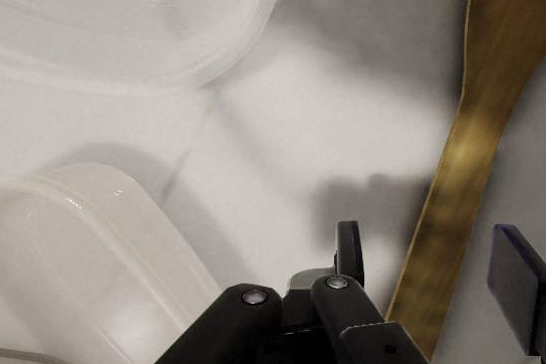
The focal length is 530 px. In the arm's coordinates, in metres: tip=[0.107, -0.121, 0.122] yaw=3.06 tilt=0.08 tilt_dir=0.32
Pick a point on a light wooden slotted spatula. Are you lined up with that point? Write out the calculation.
Light wooden slotted spatula: at (527, 0)
Where the gripper would land: (402, 172)
Offset right in the picture ≈ 0.038 m
Offset up in the picture ≈ 0.073 m
Picture right, in the arm's axes = (cos(yaw), sin(yaw)) = (cos(3.06), sin(3.06)) = (-0.997, 0.082)
Picture up, in the arm's axes = (-sin(yaw), cos(yaw)) = (-0.082, -0.997)
Move = offset right · picture right + offset up · picture up = 0.038 · (-0.997, 0.082) + 0.073 · (-0.082, -0.997) = (-0.044, -0.070) m
Target = tip + move = (0.107, -0.121) + (-0.044, -0.070) = (0.063, -0.191) m
Distance to move = √((-0.044)² + (-0.070)²) = 0.083 m
Lined up (within 0.02 m)? 0.083 ≥ 0.02, so no
